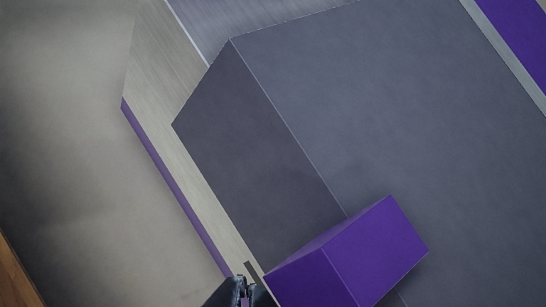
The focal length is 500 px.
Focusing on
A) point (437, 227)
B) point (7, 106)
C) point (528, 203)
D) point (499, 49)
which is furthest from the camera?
point (7, 106)

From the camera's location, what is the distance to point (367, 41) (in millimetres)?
123

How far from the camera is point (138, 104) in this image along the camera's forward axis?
170 millimetres

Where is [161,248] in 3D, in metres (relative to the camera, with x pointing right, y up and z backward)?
(-0.040, -0.034, -0.178)

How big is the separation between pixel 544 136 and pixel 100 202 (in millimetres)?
146

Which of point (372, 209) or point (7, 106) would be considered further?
point (7, 106)

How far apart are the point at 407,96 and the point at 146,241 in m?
0.11

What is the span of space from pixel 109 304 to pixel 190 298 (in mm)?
27

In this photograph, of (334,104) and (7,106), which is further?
(7,106)

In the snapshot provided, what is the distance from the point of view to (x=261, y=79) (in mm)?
100

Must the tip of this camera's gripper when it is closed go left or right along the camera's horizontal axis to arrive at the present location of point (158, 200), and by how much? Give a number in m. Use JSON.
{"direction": "left", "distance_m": 0.037}

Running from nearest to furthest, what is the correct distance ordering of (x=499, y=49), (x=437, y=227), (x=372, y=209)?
(x=372, y=209) → (x=437, y=227) → (x=499, y=49)

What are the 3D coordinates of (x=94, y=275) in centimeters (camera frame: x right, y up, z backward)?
(-6.0, -4.1, -16.8)

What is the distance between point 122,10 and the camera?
0.21 meters

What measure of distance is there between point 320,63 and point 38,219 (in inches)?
4.50

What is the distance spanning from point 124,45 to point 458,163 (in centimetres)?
14.1

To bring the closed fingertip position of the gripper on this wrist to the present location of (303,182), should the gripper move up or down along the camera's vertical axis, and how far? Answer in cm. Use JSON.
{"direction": "up", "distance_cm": 2.5}

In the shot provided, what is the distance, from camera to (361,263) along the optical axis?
0.258 feet

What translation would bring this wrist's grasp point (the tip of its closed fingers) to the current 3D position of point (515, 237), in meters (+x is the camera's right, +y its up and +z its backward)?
(0.064, 0.011, -0.005)

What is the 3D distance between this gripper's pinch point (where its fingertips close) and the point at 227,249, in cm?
5.1

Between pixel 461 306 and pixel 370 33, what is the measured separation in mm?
67

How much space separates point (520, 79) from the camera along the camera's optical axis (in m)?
0.15

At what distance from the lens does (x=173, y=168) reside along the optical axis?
6.76 inches

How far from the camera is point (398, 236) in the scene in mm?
85

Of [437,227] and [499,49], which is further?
[499,49]

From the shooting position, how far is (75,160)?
7.04 inches

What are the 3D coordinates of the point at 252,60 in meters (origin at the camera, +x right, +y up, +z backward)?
(-0.004, 0.019, -0.102)
